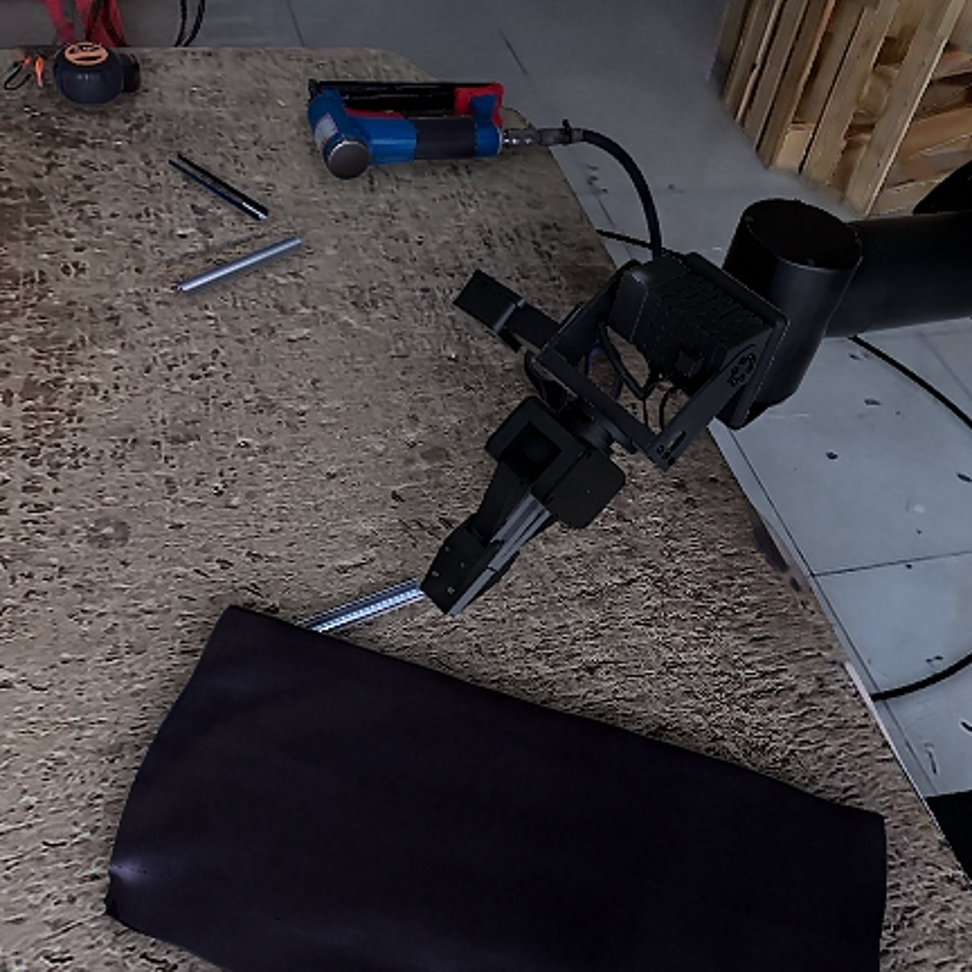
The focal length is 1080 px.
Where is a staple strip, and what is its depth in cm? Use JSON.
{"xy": [349, 615], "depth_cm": 70.8}
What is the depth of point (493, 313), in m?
0.673
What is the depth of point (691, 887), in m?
0.596
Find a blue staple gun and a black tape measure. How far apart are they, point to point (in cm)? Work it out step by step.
Blue staple gun: pixel (354, 122), depth ≈ 103.7 cm
Black tape measure: pixel (91, 64), depth ≈ 103.2 cm
Gap in the image plane ≈ 25.7 cm
Depth gap = 103.7 - 103.2 = 0.5 cm
Total distance = √(gap in the image plane² + depth gap²) = √(25.7² + 0.5²) = 25.7 cm
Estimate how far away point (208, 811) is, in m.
0.585
